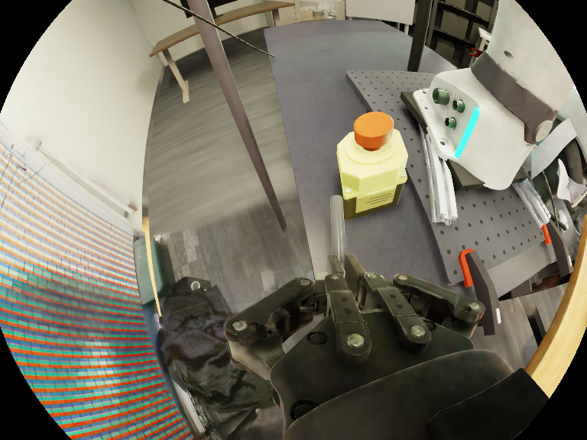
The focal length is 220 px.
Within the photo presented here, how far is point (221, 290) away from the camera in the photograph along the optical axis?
3.499 feet

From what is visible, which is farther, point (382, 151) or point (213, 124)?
point (213, 124)

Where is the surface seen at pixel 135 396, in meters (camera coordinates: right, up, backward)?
(-0.641, -0.716, -0.490)

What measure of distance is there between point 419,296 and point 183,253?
4.361ft

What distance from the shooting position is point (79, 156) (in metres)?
0.774

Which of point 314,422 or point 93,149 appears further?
point 93,149

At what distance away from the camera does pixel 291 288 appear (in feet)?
0.356

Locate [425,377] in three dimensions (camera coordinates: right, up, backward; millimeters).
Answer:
(25, -31, -28)

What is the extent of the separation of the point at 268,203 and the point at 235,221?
22.2cm

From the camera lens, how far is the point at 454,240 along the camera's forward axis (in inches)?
8.24

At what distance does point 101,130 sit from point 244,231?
134.6cm

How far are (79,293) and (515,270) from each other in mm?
1250

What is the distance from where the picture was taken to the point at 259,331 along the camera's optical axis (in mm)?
77

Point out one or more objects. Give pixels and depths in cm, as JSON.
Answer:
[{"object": "emergency stop button", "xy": [374, 156], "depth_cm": 20.2}]

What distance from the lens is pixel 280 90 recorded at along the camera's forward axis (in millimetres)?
409

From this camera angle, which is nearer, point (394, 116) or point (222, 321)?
point (394, 116)

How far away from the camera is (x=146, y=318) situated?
33.57 inches

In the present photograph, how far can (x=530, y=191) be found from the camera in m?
0.192
